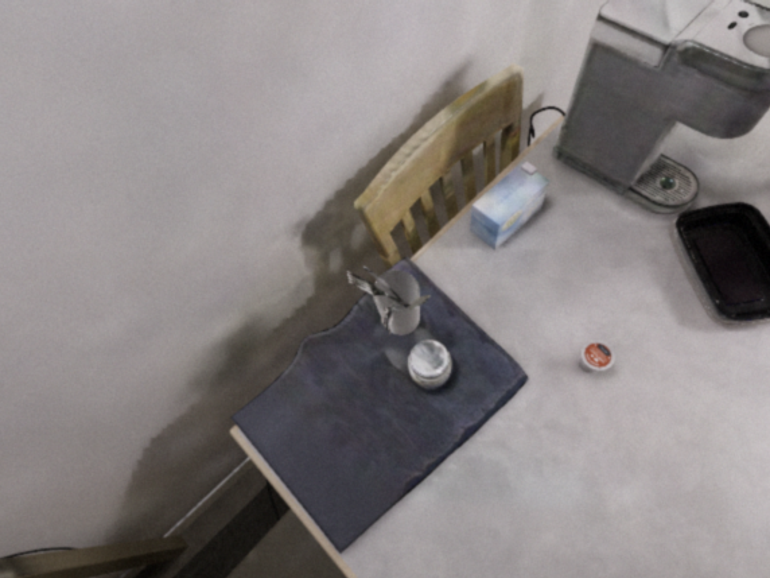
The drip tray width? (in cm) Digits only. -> 11.3
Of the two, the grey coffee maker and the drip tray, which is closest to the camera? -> grey coffee maker
